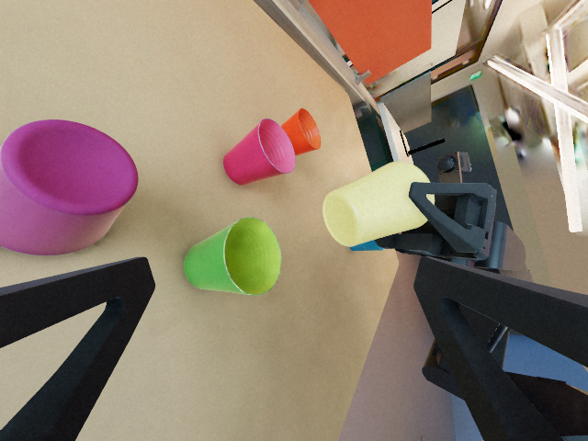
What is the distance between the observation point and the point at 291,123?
38.0 centimetres

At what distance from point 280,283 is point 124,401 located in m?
0.222

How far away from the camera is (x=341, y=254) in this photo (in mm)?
584

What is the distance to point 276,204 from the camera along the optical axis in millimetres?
403

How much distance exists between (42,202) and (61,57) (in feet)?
0.601

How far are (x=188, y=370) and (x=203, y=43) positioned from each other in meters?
0.451

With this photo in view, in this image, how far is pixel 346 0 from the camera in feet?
2.165

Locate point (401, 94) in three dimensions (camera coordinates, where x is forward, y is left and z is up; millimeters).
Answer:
(1485, -731, 855)

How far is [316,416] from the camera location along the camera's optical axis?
0.356 m

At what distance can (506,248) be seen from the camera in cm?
24.9

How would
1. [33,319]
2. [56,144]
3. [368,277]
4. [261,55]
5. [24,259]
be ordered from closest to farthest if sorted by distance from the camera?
1. [33,319]
2. [56,144]
3. [24,259]
4. [261,55]
5. [368,277]

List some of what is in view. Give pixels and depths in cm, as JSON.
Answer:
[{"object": "yellow plastic cup", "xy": [371, 219], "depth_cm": 18.8}, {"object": "green plastic cup", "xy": [243, 255], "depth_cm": 26.8}, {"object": "pink plastic cup", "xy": [256, 164], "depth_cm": 28.4}, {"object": "purple plastic cup", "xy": [84, 181], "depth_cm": 12.3}]

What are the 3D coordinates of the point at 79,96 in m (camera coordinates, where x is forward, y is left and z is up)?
(0.200, 0.196, 0.114)

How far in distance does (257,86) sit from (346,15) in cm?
53.6

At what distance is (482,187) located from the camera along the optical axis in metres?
0.203

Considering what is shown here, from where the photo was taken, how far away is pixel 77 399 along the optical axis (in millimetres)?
55

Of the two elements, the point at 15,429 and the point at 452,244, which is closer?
the point at 15,429

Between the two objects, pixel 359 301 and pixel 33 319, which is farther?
pixel 359 301
